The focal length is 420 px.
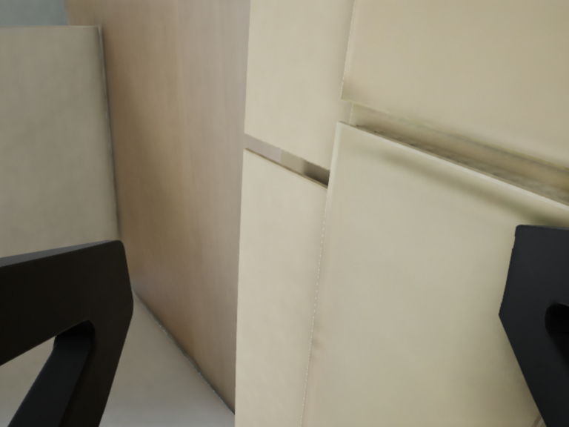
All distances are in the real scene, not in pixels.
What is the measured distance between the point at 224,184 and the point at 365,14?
0.773ft

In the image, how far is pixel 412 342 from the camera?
0.09 metres

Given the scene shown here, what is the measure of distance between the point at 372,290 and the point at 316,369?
0.133ft

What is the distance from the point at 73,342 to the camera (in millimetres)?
60

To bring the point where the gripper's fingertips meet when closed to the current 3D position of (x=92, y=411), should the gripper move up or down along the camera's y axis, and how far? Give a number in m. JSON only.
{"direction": "down", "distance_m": 0.019}

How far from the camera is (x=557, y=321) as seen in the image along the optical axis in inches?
2.33

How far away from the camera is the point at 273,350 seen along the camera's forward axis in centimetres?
14.9

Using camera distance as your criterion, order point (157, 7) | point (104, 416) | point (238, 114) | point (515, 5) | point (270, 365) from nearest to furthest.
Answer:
1. point (515, 5)
2. point (270, 365)
3. point (238, 114)
4. point (157, 7)
5. point (104, 416)

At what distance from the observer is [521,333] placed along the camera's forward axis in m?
0.07

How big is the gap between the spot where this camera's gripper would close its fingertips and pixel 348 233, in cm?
2.5

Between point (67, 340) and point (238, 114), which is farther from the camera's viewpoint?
point (238, 114)

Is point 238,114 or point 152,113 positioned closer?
point 238,114

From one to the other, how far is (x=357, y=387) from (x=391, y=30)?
84 millimetres

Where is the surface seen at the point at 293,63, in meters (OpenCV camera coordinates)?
(0.002, -0.039, 0.109)

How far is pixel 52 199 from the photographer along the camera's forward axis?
1.515 ft

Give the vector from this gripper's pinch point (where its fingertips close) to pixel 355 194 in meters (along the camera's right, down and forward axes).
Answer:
(0.011, -0.013, 0.018)

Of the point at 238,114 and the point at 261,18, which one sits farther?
the point at 238,114

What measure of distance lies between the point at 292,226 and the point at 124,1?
0.32 meters

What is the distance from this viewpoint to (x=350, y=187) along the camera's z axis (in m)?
0.09

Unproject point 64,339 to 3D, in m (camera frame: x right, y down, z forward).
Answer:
(-0.031, 0.018, 0.060)

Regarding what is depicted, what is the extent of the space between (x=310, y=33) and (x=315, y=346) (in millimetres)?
83

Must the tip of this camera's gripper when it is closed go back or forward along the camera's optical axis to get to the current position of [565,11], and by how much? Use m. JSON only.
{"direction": "back", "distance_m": 0.018}

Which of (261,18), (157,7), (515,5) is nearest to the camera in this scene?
(515,5)

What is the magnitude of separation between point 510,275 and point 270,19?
8.5 centimetres

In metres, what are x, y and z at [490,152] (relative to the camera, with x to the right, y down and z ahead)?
(0.035, -0.010, 0.072)

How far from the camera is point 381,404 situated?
0.10m

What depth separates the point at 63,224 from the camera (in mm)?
482
